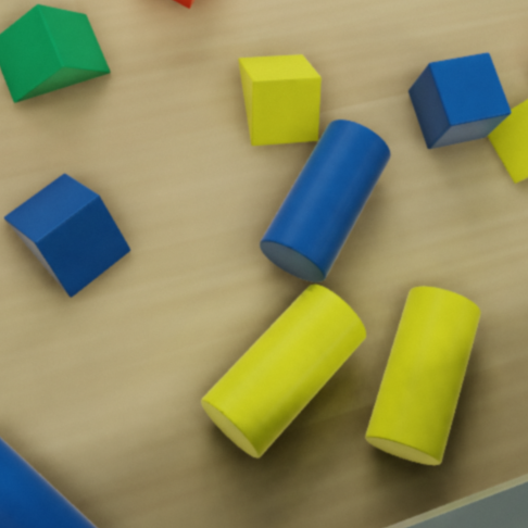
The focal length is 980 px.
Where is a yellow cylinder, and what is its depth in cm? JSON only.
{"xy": [404, 398], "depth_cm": 35.9}
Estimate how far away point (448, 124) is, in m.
0.40
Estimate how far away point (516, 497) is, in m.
0.21
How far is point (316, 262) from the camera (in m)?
0.37
